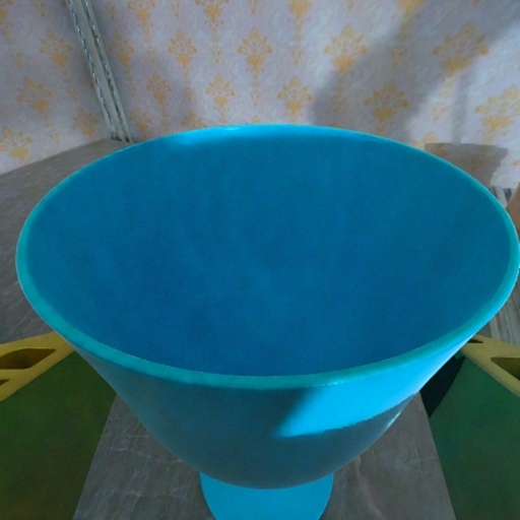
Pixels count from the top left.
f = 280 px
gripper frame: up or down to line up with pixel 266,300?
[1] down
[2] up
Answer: 1
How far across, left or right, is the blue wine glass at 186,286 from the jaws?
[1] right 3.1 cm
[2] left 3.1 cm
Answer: 2
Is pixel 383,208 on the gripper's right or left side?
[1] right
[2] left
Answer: 1
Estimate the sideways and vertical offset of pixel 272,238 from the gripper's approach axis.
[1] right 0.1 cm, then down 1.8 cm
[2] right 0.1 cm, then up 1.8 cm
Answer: 2
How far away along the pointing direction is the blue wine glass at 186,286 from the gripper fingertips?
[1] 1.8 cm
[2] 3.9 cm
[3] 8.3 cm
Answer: 1
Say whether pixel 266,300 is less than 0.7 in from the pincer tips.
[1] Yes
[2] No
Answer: 2
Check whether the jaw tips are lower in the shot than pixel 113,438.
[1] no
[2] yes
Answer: 1
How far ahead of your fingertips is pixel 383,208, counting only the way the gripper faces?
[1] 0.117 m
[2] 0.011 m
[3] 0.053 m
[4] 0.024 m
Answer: 2
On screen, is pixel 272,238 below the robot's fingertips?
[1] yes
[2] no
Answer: 2
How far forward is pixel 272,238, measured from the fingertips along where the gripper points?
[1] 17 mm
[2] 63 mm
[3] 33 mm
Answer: 3
